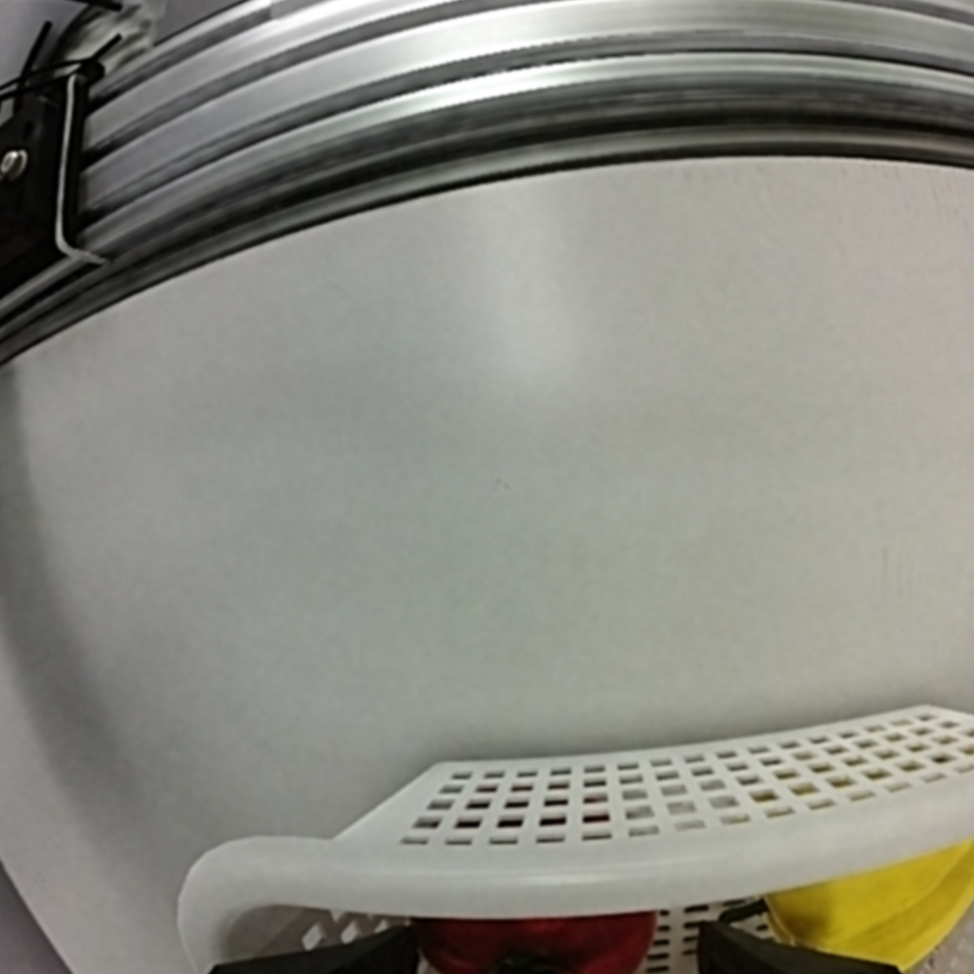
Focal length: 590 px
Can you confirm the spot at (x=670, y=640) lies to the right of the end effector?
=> Yes.
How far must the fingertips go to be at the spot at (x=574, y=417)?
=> 15.9 cm.
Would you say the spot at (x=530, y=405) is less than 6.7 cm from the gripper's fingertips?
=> No.
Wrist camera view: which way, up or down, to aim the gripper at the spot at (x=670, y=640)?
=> Up.
